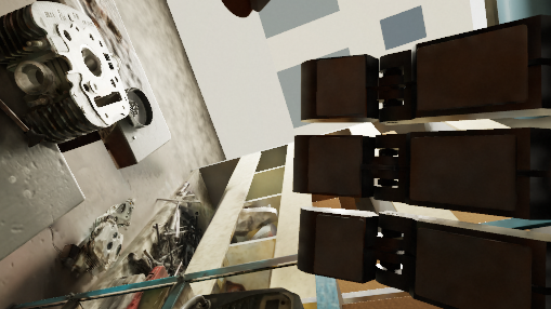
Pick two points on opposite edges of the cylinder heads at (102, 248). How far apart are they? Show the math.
True span ≈ 13.9 cm
Edges: (89, 236), (116, 260)
Apparent span = sqrt((116 - 89)^2 + (260 - 236)^2) = 36 px
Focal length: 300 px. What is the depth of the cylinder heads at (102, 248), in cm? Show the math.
Distance = focal length * true span / apparent span = 300 * 13.9 / 36 = 115.8 cm
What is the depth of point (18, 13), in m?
0.352
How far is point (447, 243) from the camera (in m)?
0.111
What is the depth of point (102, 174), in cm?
133.0
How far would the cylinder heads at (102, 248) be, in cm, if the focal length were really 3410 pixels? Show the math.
Distance = focal length * true span / apparent span = 3410 * 13.9 / 36 = 1316.6 cm
